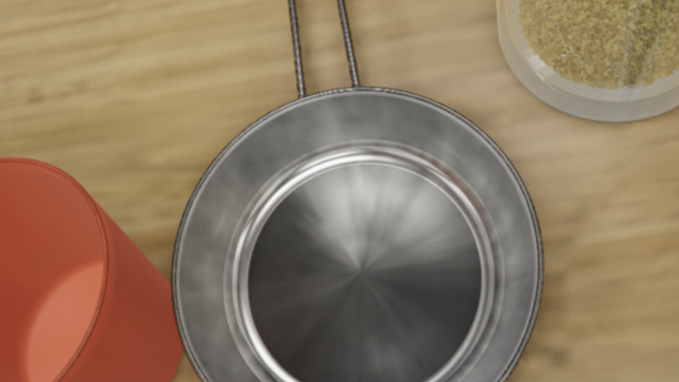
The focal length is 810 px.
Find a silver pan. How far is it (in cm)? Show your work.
Position in the image: (402, 226)
Endpoints: (218, 154), (544, 271)
Size in pixels = √((544 - 218)² + (271 - 154)²) = 346 px
Actual size ≈ 11.6 cm
Distance from the camera = focal length × actual size / size in pixels = 810 × 11.6 / 346 = 27.2 cm
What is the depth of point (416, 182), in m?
0.294
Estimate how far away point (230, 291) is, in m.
0.285
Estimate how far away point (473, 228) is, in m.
0.282
